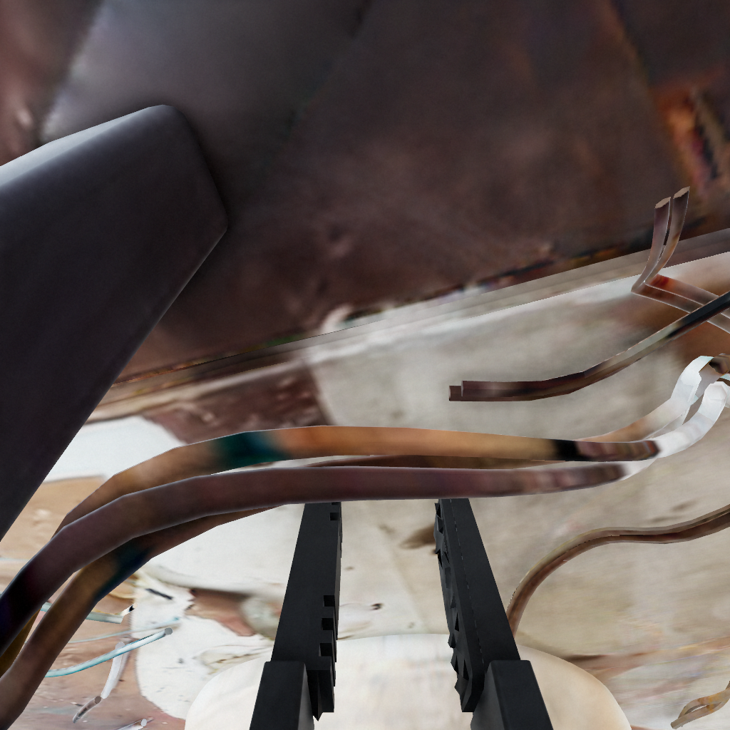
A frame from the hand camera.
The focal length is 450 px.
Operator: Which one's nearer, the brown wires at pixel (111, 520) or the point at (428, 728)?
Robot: brown wires at pixel (111, 520)
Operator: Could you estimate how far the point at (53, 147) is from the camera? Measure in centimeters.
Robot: 6.4
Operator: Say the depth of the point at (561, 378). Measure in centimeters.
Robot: 8.3
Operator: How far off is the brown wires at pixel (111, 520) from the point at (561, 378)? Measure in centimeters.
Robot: 7.5
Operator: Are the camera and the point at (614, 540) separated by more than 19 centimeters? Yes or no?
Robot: No.
